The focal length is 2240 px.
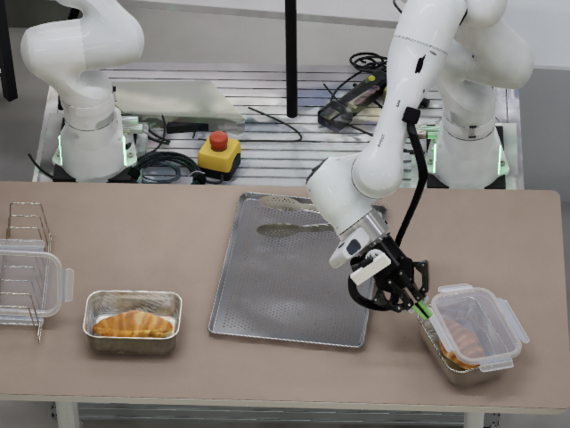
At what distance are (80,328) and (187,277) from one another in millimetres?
248

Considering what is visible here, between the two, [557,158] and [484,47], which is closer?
[484,47]

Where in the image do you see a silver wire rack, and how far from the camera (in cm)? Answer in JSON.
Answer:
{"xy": [50, 237], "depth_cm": 459.2}

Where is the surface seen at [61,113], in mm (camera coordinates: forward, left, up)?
(5066, 504, 227)

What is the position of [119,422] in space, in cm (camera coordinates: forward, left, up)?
(533.7, 39.4, -49.5)

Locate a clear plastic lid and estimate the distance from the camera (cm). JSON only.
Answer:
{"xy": [459, 319], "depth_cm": 431.1}

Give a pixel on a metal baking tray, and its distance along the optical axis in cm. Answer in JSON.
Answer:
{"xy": [244, 209], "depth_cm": 464.9}

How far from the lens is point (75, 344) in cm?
437.8

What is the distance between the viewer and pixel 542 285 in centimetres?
447.9

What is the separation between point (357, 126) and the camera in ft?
16.57

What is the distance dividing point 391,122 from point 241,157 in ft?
2.77

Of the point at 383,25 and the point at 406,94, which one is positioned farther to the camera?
the point at 383,25

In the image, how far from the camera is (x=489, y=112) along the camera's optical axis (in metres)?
4.74

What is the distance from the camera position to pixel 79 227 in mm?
4617

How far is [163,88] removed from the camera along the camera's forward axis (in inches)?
200.37

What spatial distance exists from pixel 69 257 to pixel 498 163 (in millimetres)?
972

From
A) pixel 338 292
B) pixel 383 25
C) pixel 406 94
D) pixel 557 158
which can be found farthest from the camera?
pixel 557 158

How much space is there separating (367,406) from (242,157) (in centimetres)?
90.4

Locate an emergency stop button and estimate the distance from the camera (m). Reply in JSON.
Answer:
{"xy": [223, 156], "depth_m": 4.895}

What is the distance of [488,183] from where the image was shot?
4863 mm

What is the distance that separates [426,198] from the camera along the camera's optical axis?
4669 millimetres
